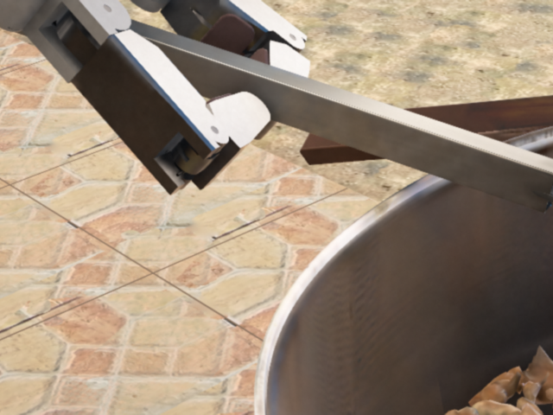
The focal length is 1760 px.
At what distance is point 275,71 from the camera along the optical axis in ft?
3.012

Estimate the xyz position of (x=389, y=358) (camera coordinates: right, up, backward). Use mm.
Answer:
(57, -76, -890)

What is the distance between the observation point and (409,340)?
0.906 meters

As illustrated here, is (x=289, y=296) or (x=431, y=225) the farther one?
(x=431, y=225)

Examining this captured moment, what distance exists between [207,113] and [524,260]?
213 mm

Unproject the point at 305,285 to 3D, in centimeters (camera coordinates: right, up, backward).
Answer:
(1.4, -3.6, -82.0)

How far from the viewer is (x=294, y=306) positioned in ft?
2.637

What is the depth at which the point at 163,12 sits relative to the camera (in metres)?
0.976

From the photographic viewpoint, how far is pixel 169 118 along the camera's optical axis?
848 millimetres

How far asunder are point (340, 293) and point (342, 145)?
0.314 metres

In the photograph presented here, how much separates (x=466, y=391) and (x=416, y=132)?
154mm

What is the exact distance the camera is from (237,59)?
0.924 m

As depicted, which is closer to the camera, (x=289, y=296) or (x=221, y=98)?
(x=289, y=296)

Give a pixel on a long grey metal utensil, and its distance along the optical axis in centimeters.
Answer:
(289, 90), 90.3 centimeters

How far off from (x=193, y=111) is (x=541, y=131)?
21.6 centimetres

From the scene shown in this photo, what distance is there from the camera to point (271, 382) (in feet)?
2.444

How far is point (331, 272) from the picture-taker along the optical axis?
0.840 metres

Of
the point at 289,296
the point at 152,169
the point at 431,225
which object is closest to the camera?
the point at 289,296
